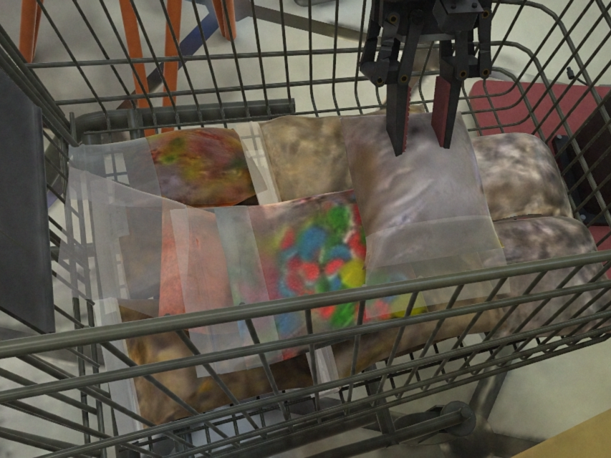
Compute the depth of the grey metal shopping cart at <13, 176> in camera coordinates. [centimeters] A rough figure will do. Number only.
60

Order pixel <484, 427> and pixel <569, 99> by distance to the camera: which is closest?
pixel <484, 427>

I want the one farther from the camera, pixel <18, 360> or pixel <488, 16>.
pixel <18, 360>

